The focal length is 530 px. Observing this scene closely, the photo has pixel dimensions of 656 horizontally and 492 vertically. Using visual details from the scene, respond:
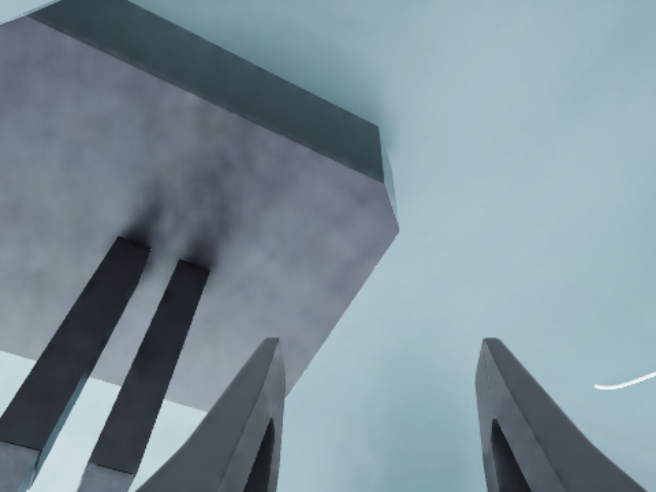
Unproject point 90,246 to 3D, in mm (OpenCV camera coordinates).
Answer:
(-362, 1, 842)

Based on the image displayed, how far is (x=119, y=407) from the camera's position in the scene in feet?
2.037

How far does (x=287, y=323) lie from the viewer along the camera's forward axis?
920 millimetres

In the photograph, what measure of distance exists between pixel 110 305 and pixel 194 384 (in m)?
0.349

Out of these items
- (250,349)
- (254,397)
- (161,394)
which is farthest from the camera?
(250,349)

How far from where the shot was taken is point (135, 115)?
2.348ft

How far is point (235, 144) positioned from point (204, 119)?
0.051 m

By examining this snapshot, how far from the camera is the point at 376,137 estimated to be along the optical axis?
2.896 ft

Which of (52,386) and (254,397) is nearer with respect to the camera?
(254,397)

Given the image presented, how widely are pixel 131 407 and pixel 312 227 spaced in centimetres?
34.3

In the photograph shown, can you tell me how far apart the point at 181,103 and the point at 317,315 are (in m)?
0.402

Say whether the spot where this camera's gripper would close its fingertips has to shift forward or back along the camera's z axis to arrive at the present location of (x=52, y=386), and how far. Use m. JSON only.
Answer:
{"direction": "forward", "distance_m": 0.499}

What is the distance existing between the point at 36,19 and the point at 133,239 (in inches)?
12.46

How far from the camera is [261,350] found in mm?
99

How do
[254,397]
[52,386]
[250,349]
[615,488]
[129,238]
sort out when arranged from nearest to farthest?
[615,488], [254,397], [52,386], [129,238], [250,349]

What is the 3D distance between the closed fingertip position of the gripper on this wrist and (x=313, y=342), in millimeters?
849

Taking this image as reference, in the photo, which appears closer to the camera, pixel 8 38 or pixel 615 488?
pixel 615 488

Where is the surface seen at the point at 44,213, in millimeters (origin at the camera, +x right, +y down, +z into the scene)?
(-414, -47, 811)

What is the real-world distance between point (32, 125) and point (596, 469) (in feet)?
2.657

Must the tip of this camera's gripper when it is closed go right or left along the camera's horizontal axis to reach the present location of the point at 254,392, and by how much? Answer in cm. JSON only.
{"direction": "left", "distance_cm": 2.2}

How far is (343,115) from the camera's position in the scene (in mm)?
889

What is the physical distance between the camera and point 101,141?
0.739 metres

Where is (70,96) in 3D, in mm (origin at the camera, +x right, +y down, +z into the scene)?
(-328, -191, 705)

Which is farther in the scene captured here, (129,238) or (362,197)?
(129,238)

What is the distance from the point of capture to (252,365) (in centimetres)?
9.4

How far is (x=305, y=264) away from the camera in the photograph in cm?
84.5

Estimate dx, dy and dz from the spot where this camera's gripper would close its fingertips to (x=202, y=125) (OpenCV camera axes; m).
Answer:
(-0.176, -0.183, 0.610)
